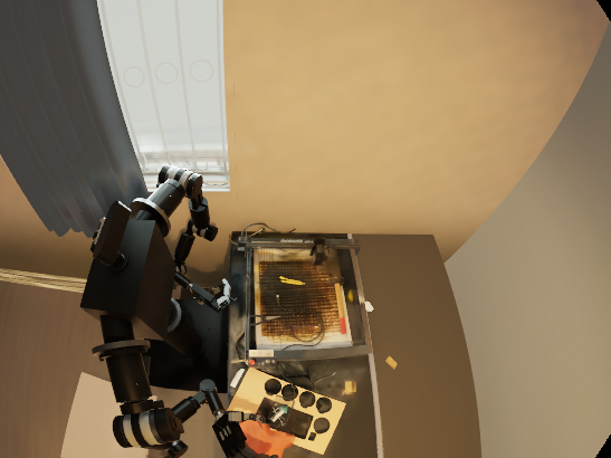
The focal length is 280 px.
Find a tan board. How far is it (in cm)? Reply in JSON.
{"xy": [290, 401], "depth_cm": 96.3}
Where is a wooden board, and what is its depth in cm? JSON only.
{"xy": [254, 382], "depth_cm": 100.6}
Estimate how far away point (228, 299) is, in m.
1.215
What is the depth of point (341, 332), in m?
1.184
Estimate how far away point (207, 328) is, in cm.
154.4
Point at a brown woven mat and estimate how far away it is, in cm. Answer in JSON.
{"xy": [289, 264], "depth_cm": 138.5}
